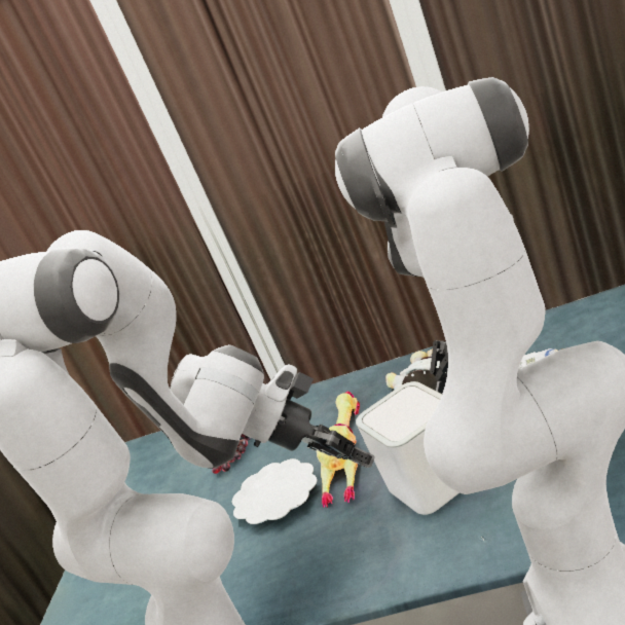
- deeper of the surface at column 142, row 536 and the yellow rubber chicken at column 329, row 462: the yellow rubber chicken at column 329, row 462
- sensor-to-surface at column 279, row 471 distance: 1.63 m
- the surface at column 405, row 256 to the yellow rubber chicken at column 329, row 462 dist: 0.45 m
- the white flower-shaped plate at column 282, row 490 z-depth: 1.58 m
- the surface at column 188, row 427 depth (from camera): 1.14 m
